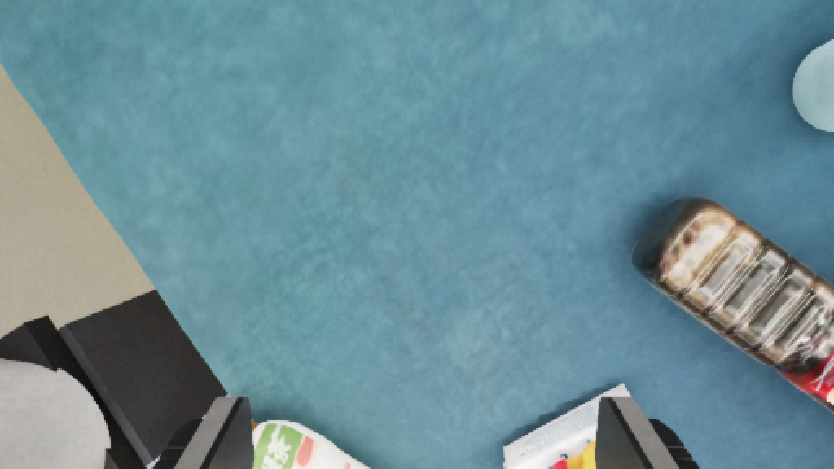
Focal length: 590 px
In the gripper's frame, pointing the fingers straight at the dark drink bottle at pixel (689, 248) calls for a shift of 6.7 inches right and 1.0 inches down.
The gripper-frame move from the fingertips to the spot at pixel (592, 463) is 4.5 inches right, 6.7 inches down and 8.0 inches forward.
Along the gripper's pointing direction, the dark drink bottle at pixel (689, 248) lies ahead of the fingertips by 8.7 inches.
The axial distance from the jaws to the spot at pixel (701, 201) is 9.3 inches.
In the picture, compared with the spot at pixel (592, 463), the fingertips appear higher.
